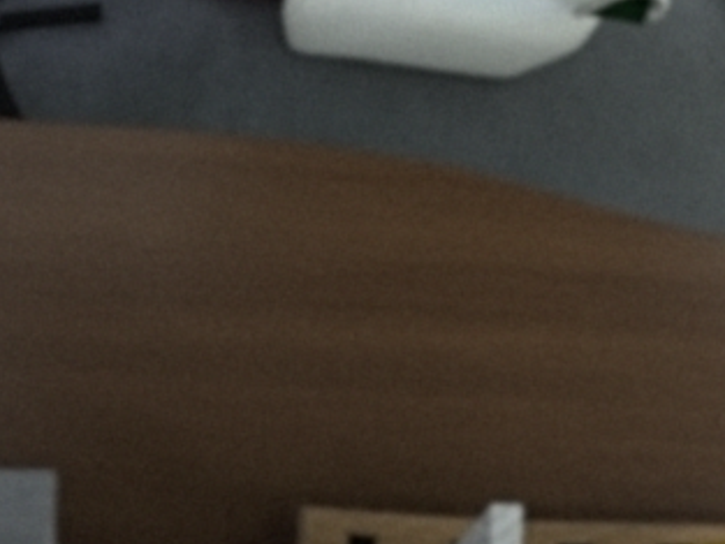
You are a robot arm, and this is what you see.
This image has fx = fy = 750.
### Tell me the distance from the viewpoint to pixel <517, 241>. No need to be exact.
30 centimetres

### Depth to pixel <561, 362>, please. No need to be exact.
28 centimetres

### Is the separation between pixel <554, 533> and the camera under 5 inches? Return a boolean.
false

